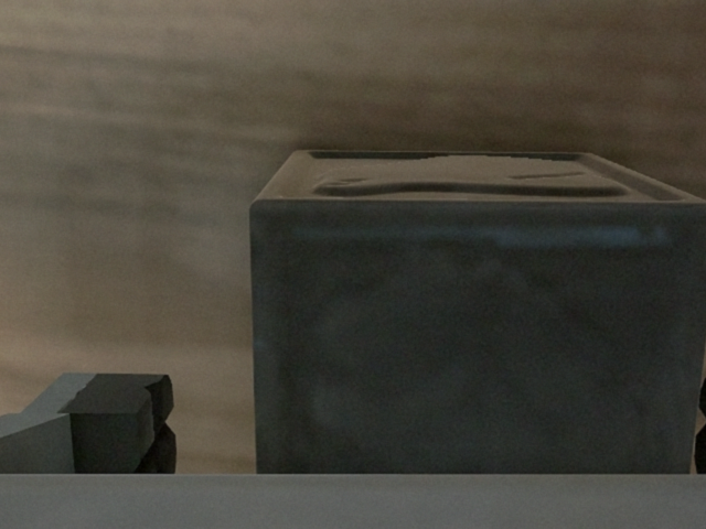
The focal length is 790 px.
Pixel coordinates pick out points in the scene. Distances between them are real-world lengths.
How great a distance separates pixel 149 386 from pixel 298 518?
0.06 meters

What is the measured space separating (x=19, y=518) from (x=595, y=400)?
0.07 metres

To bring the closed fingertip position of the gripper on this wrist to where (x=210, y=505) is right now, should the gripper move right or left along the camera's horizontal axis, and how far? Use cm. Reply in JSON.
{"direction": "left", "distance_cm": 2.3}

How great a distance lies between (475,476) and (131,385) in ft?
0.19

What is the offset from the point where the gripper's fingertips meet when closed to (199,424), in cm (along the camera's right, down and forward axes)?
(-4.3, 0.9, 4.0)

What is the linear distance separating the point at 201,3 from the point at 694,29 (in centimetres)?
8.6

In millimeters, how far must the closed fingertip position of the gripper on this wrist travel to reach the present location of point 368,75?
61

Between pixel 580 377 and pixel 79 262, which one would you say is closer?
pixel 580 377

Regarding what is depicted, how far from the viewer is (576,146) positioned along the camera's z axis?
14.1cm

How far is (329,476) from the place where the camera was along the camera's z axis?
0.06m

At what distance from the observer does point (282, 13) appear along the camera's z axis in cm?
13.7

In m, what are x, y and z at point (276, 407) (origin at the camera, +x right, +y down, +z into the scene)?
(-0.009, 0.017, 0.096)

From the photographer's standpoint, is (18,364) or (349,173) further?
(18,364)

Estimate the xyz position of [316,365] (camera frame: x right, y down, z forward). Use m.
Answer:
(-0.004, 0.012, 0.095)

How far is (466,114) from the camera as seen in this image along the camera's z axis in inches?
5.53

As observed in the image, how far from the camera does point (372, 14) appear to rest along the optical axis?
5.37 inches

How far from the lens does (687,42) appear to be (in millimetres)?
137

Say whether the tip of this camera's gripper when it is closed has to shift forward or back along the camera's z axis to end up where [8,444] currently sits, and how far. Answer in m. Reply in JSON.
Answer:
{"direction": "back", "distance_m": 0.027}

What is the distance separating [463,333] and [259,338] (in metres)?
0.02

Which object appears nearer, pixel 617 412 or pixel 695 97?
pixel 617 412

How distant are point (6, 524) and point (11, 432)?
38 millimetres

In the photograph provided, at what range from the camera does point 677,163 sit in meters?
0.14

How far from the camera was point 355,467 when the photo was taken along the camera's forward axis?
9.8cm

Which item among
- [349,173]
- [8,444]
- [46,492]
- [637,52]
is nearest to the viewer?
[46,492]

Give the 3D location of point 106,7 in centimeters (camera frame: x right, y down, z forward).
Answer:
(-4.3, -4.5, 13.7)

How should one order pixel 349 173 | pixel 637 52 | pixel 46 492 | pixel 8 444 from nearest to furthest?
1. pixel 46 492
2. pixel 8 444
3. pixel 349 173
4. pixel 637 52

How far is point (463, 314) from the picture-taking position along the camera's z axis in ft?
0.30
